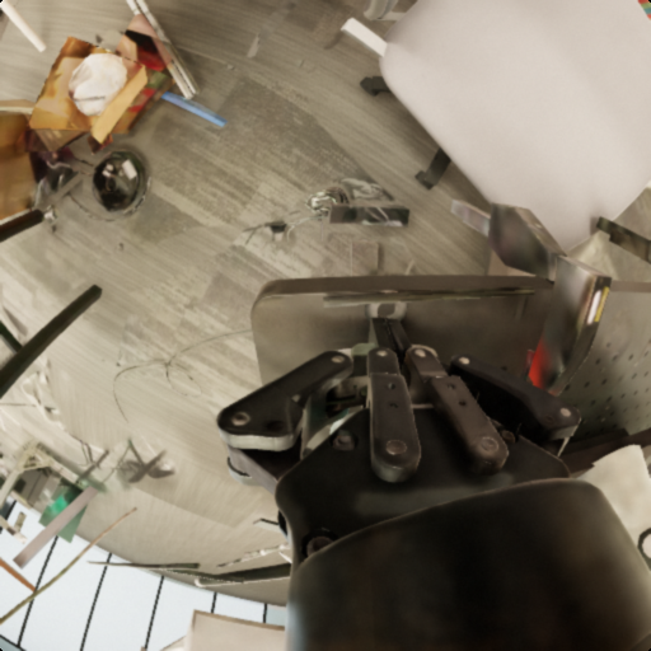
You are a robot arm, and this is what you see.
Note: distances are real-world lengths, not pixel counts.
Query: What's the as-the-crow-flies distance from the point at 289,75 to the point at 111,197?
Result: approximately 63.6 cm
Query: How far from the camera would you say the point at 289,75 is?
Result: approximately 64.8 cm
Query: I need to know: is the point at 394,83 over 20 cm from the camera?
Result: yes
